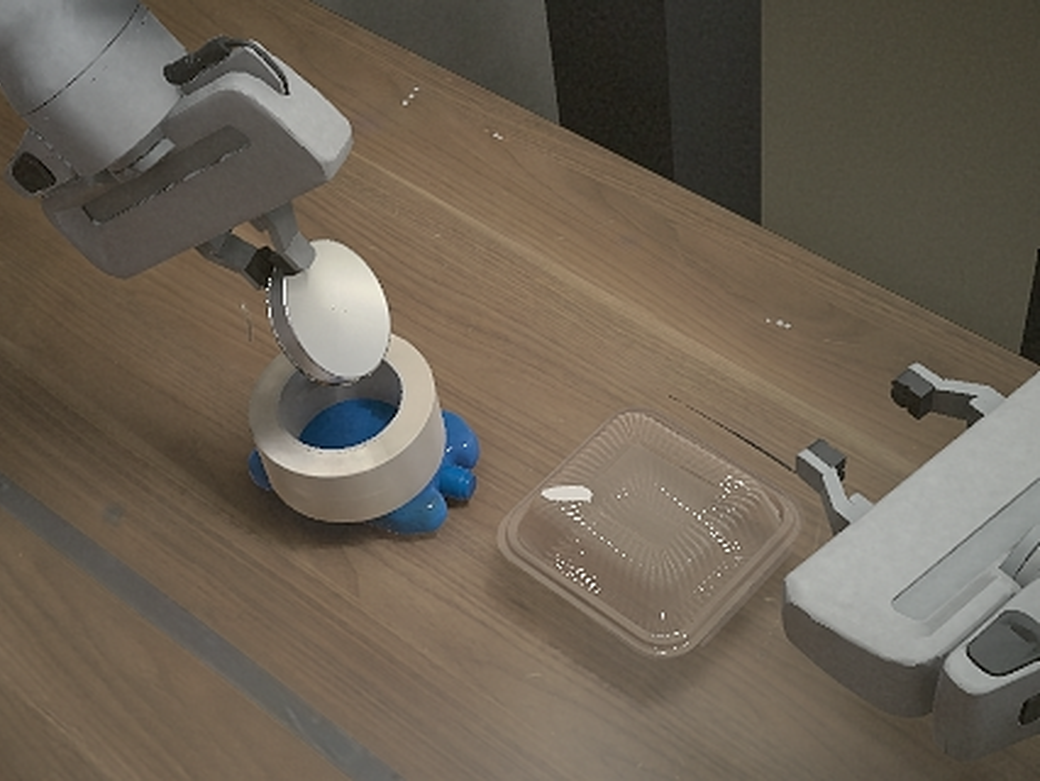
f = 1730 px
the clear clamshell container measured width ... 132 mm
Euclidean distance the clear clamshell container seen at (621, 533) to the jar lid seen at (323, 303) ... 213 mm
